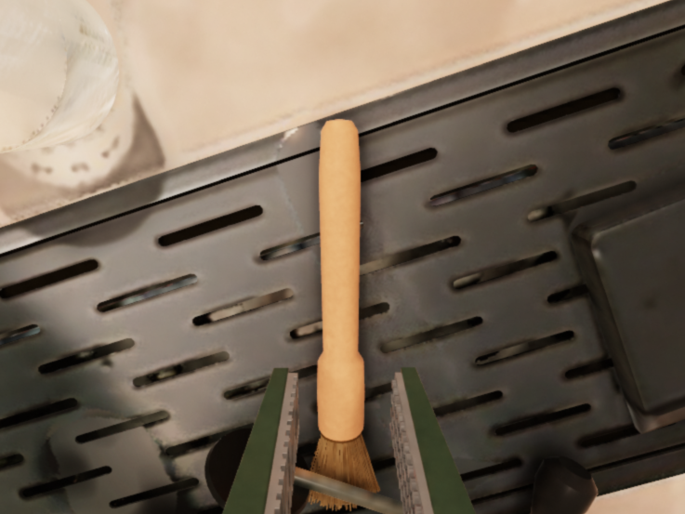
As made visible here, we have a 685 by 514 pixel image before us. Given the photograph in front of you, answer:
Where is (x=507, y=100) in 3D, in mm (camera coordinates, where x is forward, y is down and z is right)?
(187, -58, 61)

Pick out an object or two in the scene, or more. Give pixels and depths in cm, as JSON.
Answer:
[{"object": "wooden brush", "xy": [329, 455], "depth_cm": 20.3}]

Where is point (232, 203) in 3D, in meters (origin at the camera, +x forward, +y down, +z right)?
(0.195, -0.021, -0.043)

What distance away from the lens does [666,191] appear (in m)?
0.189

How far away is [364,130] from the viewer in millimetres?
188

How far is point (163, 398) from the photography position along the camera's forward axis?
21.5 cm

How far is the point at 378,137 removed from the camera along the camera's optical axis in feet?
0.622

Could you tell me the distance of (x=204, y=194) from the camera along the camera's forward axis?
0.637 ft

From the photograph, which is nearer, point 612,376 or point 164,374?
point 612,376

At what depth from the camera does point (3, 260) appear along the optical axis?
0.655ft

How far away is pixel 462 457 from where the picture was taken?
0.224 metres

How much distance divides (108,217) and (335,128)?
0.100 m

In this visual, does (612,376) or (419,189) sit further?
(612,376)

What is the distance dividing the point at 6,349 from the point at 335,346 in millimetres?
141

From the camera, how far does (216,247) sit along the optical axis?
199 mm

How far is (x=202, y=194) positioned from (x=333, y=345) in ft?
0.255

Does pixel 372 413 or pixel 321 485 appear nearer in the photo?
pixel 321 485

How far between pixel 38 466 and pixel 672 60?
310 millimetres
